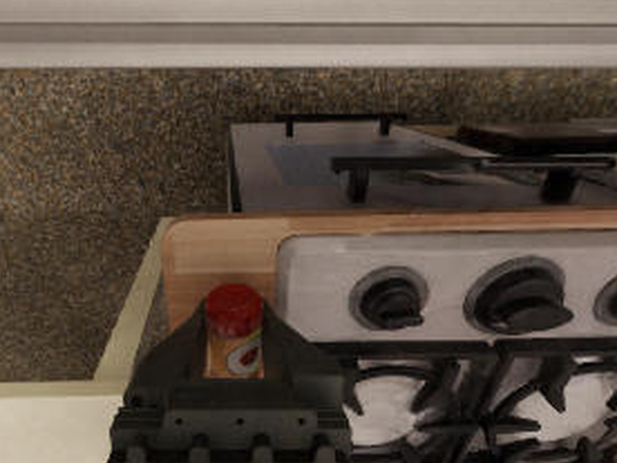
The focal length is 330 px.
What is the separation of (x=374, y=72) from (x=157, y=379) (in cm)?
70.7

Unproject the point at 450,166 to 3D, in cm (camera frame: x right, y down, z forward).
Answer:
(9.1, -4.7, 27.5)

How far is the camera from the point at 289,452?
109 millimetres

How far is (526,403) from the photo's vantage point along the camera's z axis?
29.1 cm

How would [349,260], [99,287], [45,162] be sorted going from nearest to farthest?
[349,260] → [45,162] → [99,287]

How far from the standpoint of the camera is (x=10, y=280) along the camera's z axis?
2.153ft

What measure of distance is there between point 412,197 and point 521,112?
654 mm

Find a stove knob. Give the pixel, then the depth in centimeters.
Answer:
(528, 294), 23.3 centimeters

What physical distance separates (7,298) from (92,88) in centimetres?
58.7

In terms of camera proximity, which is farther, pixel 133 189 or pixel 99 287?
pixel 99 287

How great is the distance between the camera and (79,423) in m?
0.275

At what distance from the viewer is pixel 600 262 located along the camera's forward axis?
0.250 meters

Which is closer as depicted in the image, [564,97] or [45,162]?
[45,162]

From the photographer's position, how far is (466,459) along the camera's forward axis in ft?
1.034

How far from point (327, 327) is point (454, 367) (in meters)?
0.081

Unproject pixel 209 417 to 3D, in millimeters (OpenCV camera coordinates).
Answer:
(-35, 60, 101)

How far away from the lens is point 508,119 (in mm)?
815

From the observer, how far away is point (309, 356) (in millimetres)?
140
